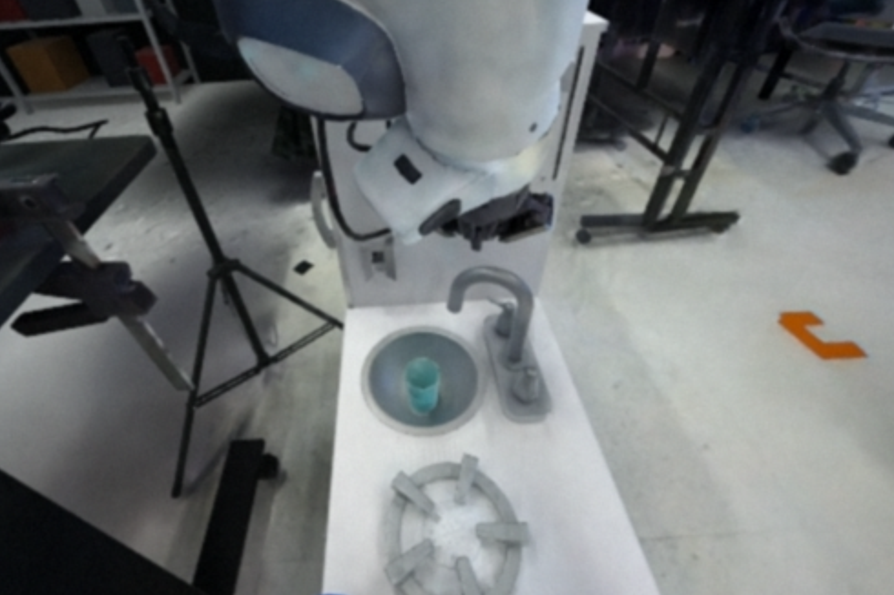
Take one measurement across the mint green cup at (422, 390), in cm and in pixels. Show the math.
Actual size ≈ 7.3 cm
Edges: (422, 358), (422, 412)
Apparent size = 412 - 358 = 54 px
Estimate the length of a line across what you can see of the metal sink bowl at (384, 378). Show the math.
Actual size ≈ 16.4 cm
Edges: (361, 380), (487, 380)
Apparent size = 487 - 361 = 126 px
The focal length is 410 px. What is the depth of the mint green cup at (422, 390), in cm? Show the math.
Distance = focal length × actual size / apparent size = 410 × 7.3 / 54 = 55.4 cm
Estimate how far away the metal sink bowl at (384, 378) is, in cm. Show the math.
Distance = focal length × actual size / apparent size = 410 × 16.4 / 126 = 53.4 cm
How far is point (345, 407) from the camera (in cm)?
51.5
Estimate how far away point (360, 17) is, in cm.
16.5
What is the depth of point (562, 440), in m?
0.469
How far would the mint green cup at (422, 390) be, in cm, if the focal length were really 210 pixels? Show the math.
Distance = focal length × actual size / apparent size = 210 × 7.3 / 54 = 28.4 cm
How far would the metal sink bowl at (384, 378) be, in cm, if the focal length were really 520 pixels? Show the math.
Distance = focal length × actual size / apparent size = 520 × 16.4 / 126 = 67.7 cm
